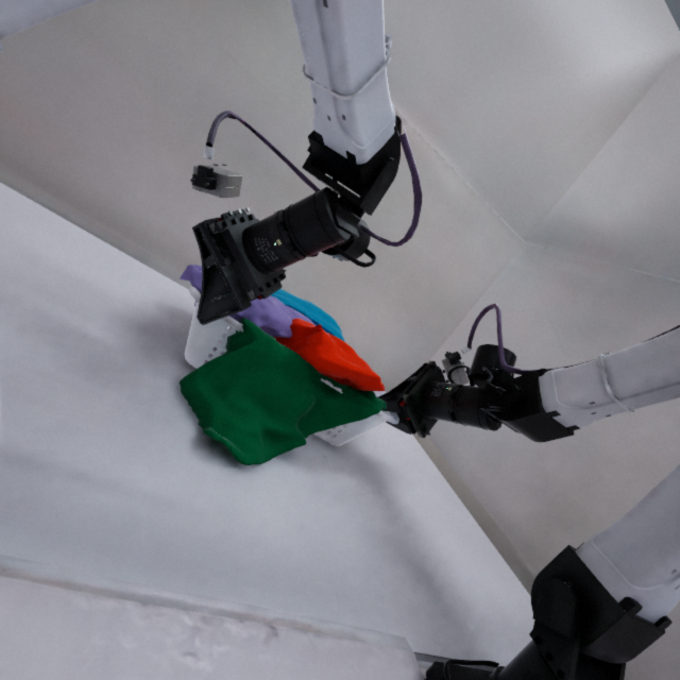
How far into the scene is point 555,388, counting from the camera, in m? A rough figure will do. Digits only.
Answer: 0.46
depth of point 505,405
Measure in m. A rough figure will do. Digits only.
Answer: 0.48
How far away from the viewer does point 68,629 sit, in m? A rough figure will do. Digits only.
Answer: 0.21
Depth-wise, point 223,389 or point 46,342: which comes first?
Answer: point 46,342
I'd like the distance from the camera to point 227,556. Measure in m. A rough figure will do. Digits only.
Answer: 0.33
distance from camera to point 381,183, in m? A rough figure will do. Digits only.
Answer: 0.40
